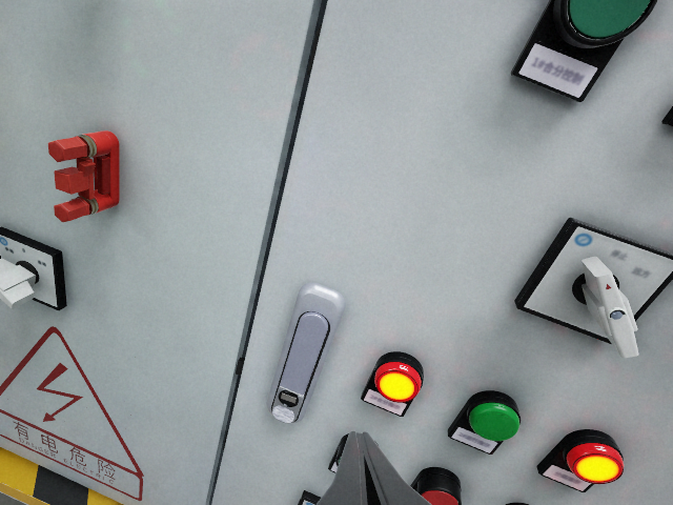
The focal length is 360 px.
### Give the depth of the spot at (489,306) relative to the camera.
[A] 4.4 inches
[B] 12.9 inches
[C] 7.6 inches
C

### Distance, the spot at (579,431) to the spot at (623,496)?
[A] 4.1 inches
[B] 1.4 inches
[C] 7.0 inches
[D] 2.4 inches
D

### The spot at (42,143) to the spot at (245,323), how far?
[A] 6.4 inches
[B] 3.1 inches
A

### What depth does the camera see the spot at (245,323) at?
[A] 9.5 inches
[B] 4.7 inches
A

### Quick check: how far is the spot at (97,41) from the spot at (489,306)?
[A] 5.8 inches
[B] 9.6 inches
B

